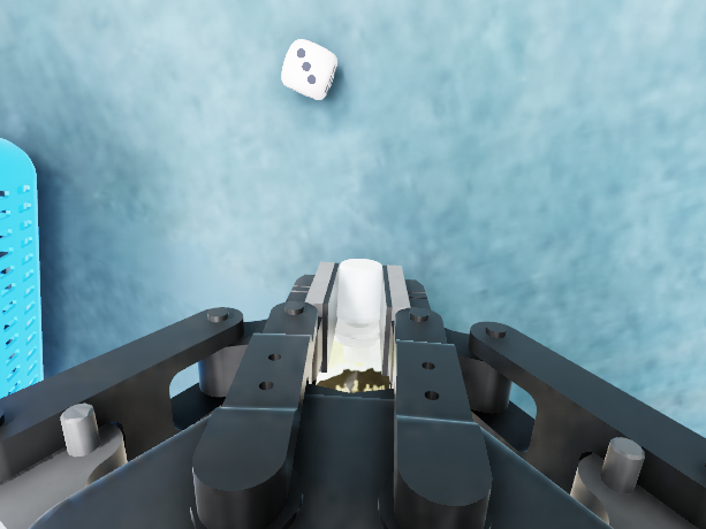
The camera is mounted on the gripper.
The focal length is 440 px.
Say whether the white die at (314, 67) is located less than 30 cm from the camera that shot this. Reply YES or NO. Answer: YES.
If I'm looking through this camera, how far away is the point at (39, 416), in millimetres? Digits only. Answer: 74
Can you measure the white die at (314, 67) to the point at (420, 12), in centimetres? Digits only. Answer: 5.0
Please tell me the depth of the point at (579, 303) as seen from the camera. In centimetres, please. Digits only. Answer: 20.4
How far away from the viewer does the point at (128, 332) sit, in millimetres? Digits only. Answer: 217
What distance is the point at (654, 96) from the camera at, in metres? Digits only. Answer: 0.180
